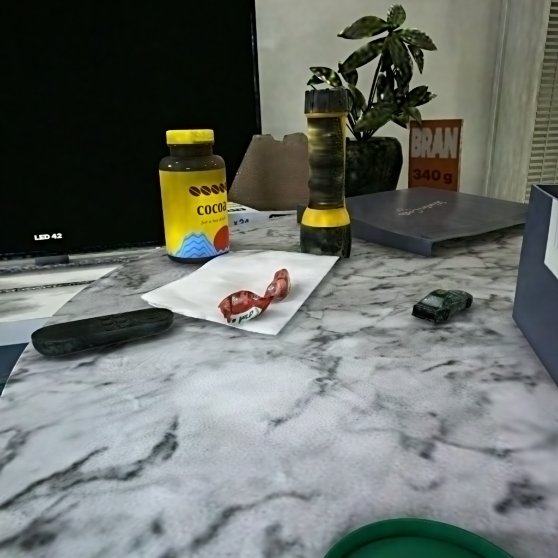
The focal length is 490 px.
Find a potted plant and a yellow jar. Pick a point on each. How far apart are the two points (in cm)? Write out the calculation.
Potted plant: at (363, 173), depth ≈ 105.1 cm
Yellow jar: at (184, 205), depth ≈ 58.3 cm
Offset in the image plane ≈ 32.2 cm
Depth offset = 105.1 − 58.3 = 46.8 cm
Distance = √(offset in the image plane² + depth offset²) = √(32.2² + 46.8²) = 56.8 cm
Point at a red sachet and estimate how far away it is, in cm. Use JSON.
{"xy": [280, 287], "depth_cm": 46.8}
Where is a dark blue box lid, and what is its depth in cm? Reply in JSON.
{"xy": [424, 225], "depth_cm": 69.3}
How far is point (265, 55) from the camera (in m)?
1.294
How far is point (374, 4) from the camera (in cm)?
134.1
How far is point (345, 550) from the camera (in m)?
0.202
